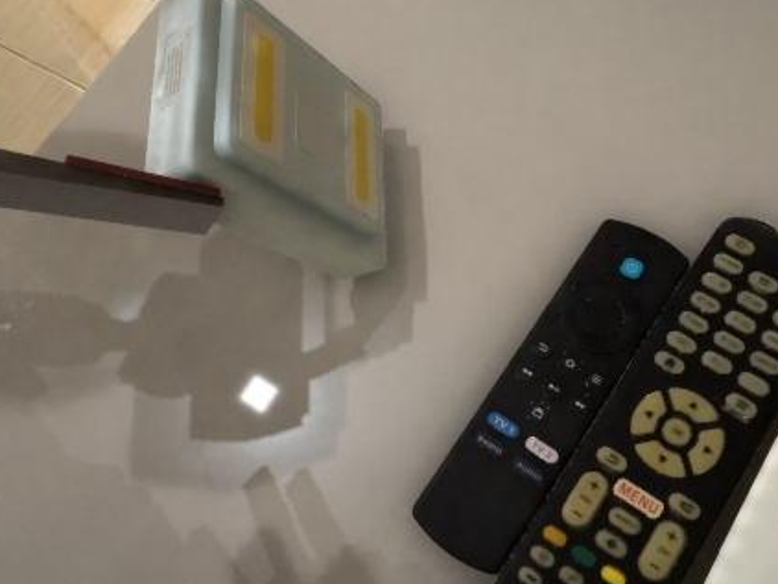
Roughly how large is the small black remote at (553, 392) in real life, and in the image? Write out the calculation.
True size ≈ 14.3 cm
Edge pixels: (447, 552), (658, 235)
Apparent size = sqrt((658 - 447)^2 + (552 - 235)^2) = 381 px
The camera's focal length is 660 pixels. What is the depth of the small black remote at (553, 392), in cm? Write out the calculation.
Depth = focal length * true size / apparent size = 660 * 14.3 / 381 = 24.8 cm
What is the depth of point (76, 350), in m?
0.303
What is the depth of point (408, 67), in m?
0.322
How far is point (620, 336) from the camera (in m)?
0.248
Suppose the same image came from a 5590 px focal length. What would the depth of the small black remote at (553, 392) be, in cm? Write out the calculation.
Depth = focal length * true size / apparent size = 5590 * 14.3 / 381 = 209.8 cm
